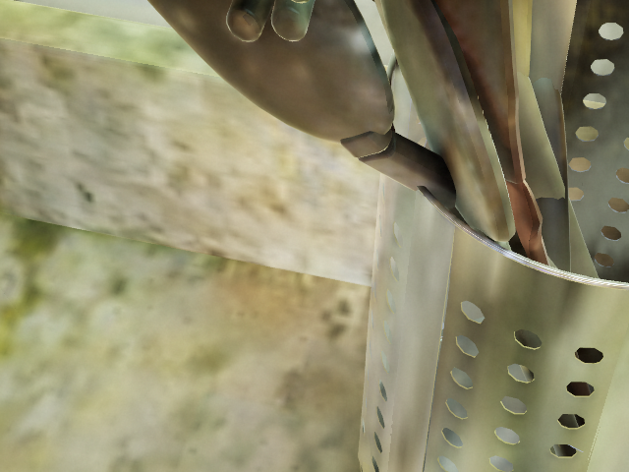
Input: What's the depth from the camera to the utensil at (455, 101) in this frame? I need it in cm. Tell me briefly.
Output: Maybe 33.1 cm.
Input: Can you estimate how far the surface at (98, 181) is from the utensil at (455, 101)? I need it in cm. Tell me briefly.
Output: Just about 25.8 cm.
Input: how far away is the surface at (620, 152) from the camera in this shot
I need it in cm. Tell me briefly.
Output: Looks like 48.5 cm.
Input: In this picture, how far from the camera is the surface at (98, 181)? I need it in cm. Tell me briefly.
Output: I'd estimate 56.3 cm.
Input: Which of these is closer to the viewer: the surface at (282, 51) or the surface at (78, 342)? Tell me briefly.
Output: That would be the surface at (282, 51).
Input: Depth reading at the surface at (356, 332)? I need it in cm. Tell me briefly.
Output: 56.2 cm from the camera.
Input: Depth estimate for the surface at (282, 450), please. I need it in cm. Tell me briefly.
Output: The camera is 53.0 cm from the surface at (282, 450).
